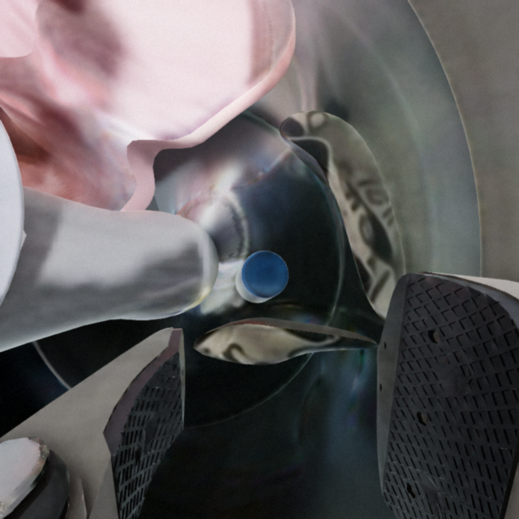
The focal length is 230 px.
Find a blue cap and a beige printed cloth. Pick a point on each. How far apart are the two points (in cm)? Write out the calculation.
Blue cap: at (263, 269), depth ~ 18.7 cm
Beige printed cloth: at (335, 153), depth ~ 14.7 cm
Offset across the image ~ 8.9 cm
Depth offset = 18.7 - 14.7 = 4.0 cm
Distance = sqrt(offset across the image**2 + depth offset**2) = sqrt(8.9**2 + 4.0**2) = 9.8 cm
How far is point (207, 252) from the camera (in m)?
0.232
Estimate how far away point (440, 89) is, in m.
0.114
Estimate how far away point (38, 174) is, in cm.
15.6
